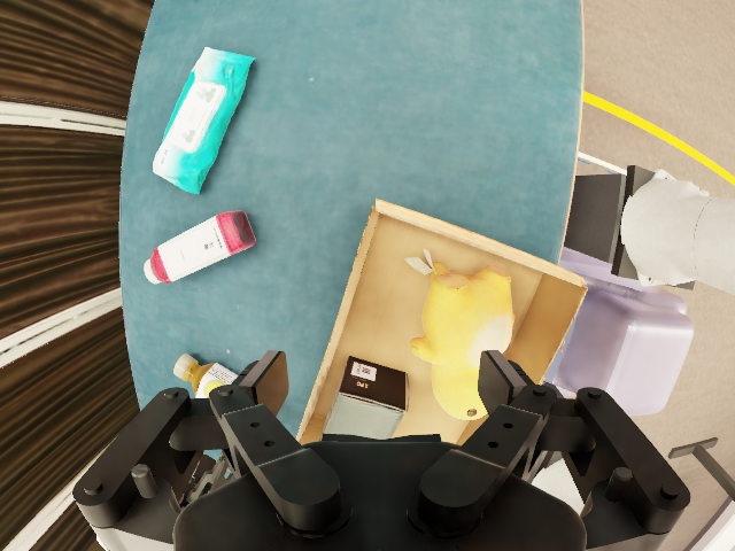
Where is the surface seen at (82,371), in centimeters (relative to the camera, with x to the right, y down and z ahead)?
(-78.0, 26.2, 67.0)

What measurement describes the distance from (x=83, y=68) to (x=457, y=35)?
0.828 metres

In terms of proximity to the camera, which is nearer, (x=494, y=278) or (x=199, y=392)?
(x=494, y=278)

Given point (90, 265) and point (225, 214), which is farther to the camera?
point (90, 265)

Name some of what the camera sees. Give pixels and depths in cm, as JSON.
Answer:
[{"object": "yellow plush duck", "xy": [454, 299], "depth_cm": 34.2}, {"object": "red drink bottle", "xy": [182, 251], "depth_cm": 41.1}]

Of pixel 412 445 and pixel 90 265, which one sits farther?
pixel 90 265

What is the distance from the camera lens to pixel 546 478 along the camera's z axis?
0.493 meters

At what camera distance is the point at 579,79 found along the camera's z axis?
367 millimetres

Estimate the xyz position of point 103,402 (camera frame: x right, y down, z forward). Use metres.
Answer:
(-0.804, 0.387, 0.765)

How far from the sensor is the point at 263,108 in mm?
415

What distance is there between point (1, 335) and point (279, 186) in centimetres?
69.3

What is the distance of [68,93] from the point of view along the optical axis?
49.9cm

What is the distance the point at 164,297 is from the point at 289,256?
0.241 m

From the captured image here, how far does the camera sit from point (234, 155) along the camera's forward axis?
0.433m

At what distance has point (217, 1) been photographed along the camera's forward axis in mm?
373

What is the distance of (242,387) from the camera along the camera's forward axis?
107 millimetres

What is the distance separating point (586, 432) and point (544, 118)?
0.441 metres

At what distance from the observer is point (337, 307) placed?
47.4 centimetres
